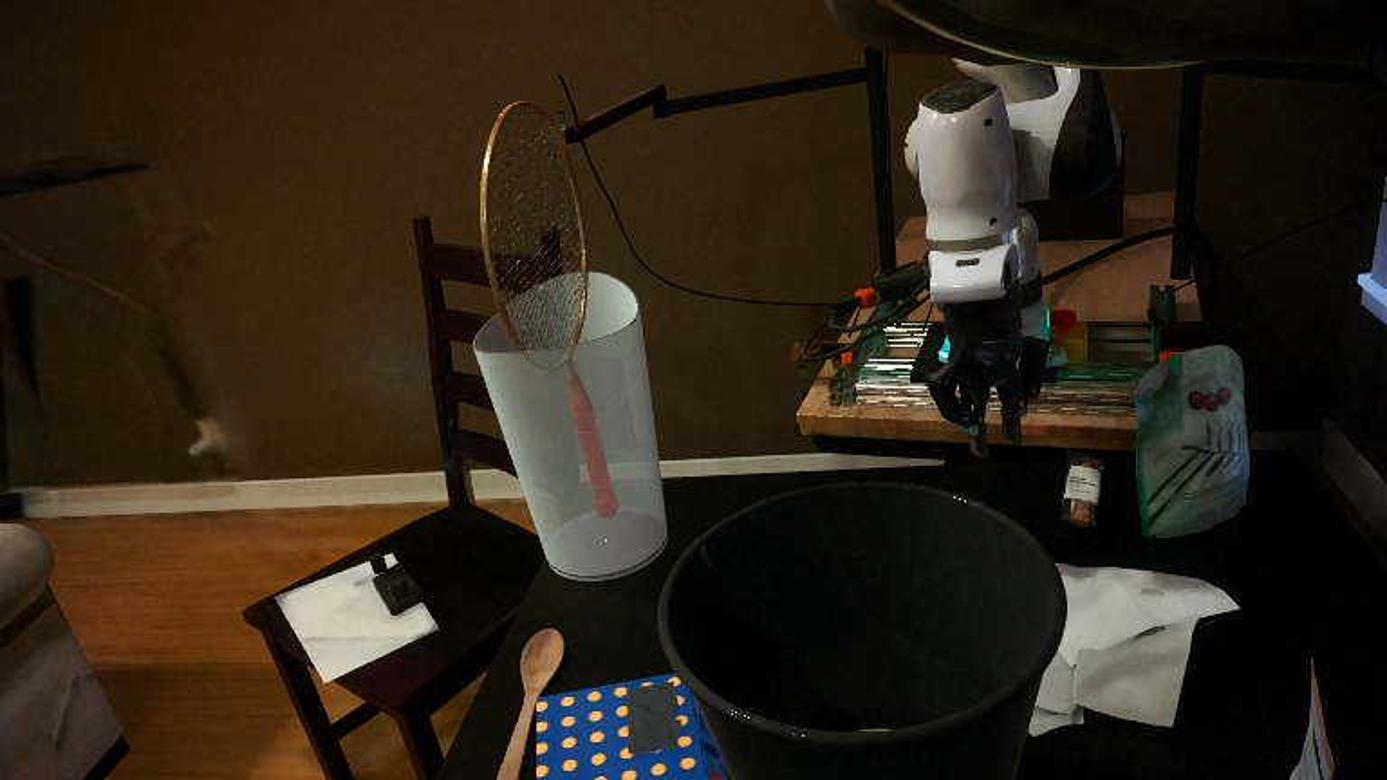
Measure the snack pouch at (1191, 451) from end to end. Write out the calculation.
Real size ≈ 21.0 cm
Edge pixels: (1184, 352), (1197, 532)
Size in pixels = √((1197 - 1184)² + (532 - 352)²) = 180 px
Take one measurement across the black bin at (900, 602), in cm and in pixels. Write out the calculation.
Real size ≈ 26.4 cm
Edge pixels: (659, 631), (1063, 631)
Size in pixels = 1063 - 659 = 404 px
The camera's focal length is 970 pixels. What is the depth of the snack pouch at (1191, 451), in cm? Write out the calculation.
Distance = focal length × real size / size in pixels = 970 × 21.0 / 180 = 113.2 cm
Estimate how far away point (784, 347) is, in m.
2.60
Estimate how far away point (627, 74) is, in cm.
234.6
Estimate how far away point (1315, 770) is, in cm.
62.9
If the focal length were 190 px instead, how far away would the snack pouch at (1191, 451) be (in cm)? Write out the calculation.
Distance = focal length × real size / size in pixels = 190 × 21.0 / 180 = 22.2 cm
